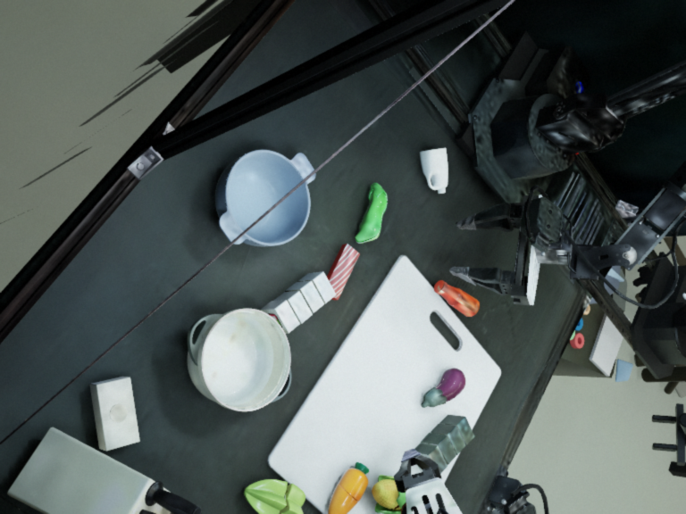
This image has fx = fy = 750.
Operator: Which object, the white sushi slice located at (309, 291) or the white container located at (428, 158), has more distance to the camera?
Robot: the white container
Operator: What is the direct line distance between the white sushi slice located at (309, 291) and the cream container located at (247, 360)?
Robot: approximately 4.6 inches
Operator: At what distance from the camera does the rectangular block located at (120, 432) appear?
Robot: approximately 32.0 inches
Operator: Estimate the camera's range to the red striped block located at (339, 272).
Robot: approximately 40.4 inches
